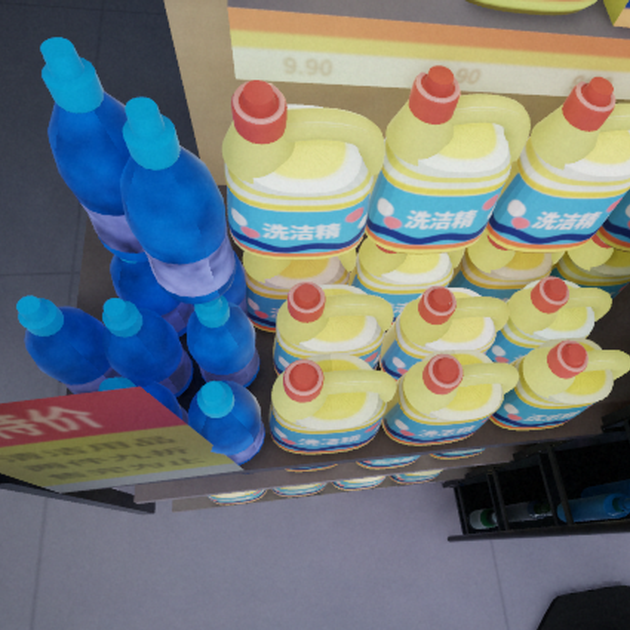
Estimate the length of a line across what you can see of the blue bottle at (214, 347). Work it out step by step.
Actual size ≈ 7.6 cm
Endpoints: (191, 355), (254, 334)
Size in the image = √((254 − 191)² + (355 − 334)²) = 66 px
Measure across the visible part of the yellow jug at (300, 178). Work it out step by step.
Actual size ≈ 13.4 cm
Endpoints: (224, 158), (369, 197)
Size in the image = √((369 − 224)² + (197 − 158)²) = 150 px
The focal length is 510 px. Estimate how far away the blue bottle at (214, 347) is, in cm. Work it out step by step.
Depth = focal length × actual size ÷ size in the image = 510 × 7.6 ÷ 66 = 58.7 cm
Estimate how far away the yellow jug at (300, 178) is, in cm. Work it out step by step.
Depth = focal length × actual size ÷ size in the image = 510 × 13.4 ÷ 150 = 45.6 cm
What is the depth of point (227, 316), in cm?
55.5
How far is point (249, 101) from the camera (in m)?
0.376
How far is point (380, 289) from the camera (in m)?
0.690
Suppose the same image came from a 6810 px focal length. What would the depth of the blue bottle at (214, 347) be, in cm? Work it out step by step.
Depth = focal length × actual size ÷ size in the image = 6810 × 7.6 ÷ 66 = 784.2 cm
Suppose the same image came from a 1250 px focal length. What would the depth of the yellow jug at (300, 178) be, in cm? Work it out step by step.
Depth = focal length × actual size ÷ size in the image = 1250 × 13.4 ÷ 150 = 111.7 cm
